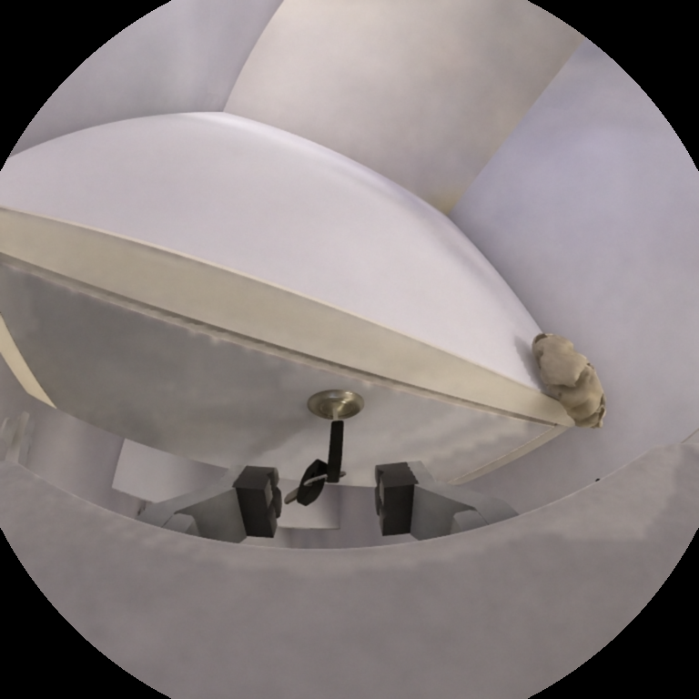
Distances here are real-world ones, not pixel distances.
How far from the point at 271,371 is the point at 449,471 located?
215mm

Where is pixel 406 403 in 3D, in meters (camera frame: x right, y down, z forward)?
(0.027, 0.026, 0.126)

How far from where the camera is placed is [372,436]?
153 mm

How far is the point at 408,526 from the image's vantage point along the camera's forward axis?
0.064 meters

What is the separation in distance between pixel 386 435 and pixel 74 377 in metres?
0.196

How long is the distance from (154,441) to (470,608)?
221 mm

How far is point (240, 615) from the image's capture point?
17 mm

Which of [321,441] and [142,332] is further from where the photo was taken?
[321,441]

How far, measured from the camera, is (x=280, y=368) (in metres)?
0.101

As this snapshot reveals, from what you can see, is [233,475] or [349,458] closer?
[233,475]

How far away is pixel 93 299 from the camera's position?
6.7 centimetres

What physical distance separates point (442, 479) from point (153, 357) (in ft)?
0.931

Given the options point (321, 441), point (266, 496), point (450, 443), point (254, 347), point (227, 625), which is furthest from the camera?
point (450, 443)

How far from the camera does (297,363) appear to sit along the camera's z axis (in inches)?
3.92

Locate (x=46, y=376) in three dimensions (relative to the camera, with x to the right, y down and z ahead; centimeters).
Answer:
(-20.5, 1.8, 9.8)

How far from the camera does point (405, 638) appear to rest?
0.049 feet

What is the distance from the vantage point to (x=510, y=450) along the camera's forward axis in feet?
0.700
